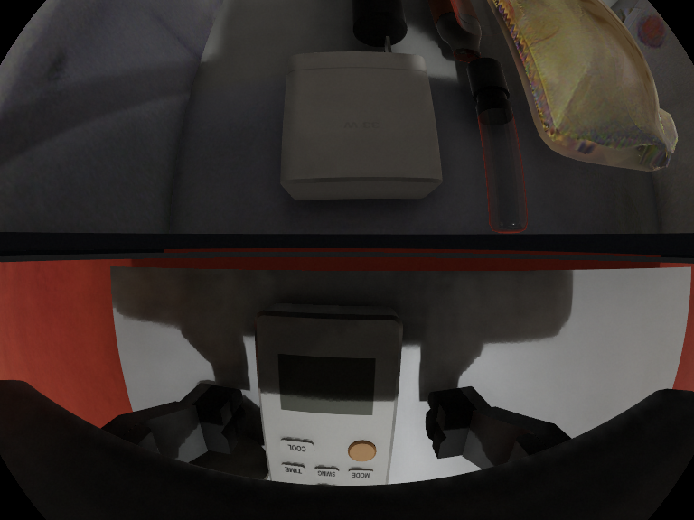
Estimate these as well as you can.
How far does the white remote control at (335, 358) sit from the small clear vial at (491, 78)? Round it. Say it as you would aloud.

thirteen centimetres

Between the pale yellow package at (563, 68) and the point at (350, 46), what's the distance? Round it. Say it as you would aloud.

eleven centimetres

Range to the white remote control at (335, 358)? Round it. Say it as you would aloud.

seven centimetres

